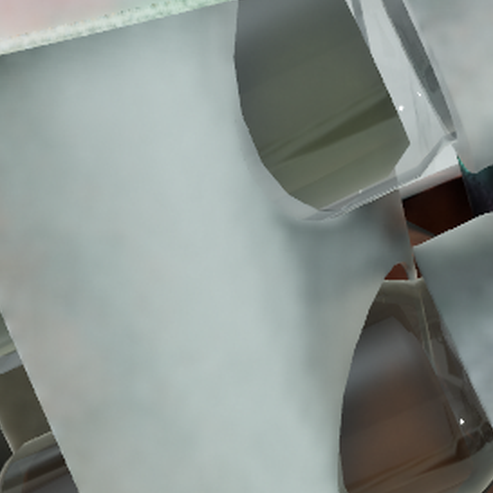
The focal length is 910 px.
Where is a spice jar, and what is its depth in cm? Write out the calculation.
Location: (475, 344)
Edges: (389, 280), (487, 492)
Size in pixels = sqrt((487 - 389)^2 + (492 - 280)^2) = 234 px
Physical size: about 3.8 cm
Distance from the camera = focal length * physical size / size in pixels = 910 * 3.8 / 234 = 14.8 cm
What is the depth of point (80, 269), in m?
0.10
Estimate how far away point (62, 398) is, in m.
0.11
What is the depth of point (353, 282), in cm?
14.0
